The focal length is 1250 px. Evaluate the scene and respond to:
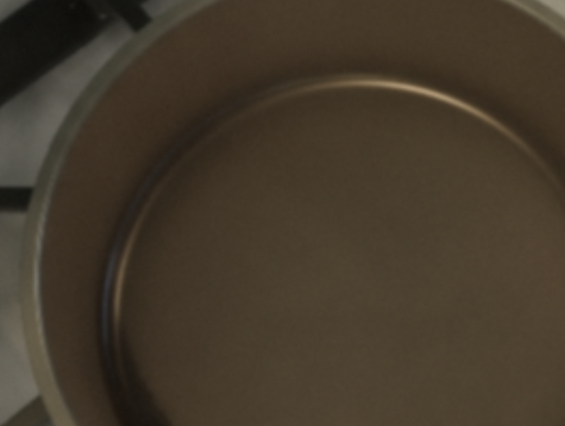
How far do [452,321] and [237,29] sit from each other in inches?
3.85

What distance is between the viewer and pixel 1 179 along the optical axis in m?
0.413

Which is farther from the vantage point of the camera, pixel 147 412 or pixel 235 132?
pixel 235 132

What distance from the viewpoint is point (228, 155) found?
0.358 metres

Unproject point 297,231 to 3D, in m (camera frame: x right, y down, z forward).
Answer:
(0.004, 0.005, 0.350)

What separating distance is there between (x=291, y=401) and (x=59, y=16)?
15.1cm

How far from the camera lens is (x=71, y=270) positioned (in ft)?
1.047

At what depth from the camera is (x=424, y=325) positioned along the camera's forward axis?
1.114 ft

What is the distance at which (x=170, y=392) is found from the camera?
1.107 feet

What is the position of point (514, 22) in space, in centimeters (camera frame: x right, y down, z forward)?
(6.0, -4.9, 31.7)

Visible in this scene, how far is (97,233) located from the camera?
0.336 m

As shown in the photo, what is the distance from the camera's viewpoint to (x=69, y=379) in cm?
29.8

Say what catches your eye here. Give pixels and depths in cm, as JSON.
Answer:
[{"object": "saucepan", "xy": [404, 297], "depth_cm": 34.2}]

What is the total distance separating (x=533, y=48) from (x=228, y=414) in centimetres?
12.5

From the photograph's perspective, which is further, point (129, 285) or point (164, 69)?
point (129, 285)

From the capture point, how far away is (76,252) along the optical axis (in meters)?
0.322

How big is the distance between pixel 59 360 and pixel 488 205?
0.418ft
